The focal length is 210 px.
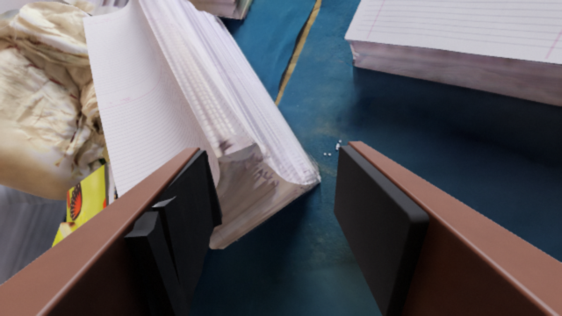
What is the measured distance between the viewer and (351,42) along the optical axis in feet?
1.183

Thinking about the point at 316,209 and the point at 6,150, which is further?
the point at 6,150

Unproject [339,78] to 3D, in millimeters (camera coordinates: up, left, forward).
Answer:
(171, -125, 446)

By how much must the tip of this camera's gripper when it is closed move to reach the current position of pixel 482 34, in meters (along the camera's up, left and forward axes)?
(0.165, -0.258, 0.196)

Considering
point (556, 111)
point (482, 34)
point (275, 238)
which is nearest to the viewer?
point (482, 34)

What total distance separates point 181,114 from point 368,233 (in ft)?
1.142

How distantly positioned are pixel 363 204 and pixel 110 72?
56.9 cm

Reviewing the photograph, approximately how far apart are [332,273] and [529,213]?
11.86 inches

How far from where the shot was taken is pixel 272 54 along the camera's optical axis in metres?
0.543

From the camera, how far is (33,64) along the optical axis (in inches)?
23.81

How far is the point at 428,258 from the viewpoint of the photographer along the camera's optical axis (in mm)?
33

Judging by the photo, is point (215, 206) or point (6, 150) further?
point (6, 150)

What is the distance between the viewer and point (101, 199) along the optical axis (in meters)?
0.487

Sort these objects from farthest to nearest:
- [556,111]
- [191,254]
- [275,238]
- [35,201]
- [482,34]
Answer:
[35,201] → [275,238] → [556,111] → [482,34] → [191,254]

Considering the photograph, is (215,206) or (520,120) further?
(520,120)

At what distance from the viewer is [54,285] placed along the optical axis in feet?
0.072

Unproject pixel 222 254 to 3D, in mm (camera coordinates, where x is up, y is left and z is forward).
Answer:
(-242, 145, 518)

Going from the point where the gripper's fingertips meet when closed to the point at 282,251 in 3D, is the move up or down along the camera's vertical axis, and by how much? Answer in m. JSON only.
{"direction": "down", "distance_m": 0.192}

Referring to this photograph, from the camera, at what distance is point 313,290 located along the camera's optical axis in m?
0.403

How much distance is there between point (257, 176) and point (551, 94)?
0.410 meters

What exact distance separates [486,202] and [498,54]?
20.3 centimetres

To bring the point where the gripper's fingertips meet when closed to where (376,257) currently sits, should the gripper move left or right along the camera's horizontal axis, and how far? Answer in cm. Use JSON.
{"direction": "right", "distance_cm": 2.2}

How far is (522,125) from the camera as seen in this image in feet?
0.994

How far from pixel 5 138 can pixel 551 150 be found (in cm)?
119.1

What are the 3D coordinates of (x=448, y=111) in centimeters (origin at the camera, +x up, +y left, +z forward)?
(7.7, -27.9, 34.7)

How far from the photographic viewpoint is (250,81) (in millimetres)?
502

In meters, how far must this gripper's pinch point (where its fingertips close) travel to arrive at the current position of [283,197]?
0.287
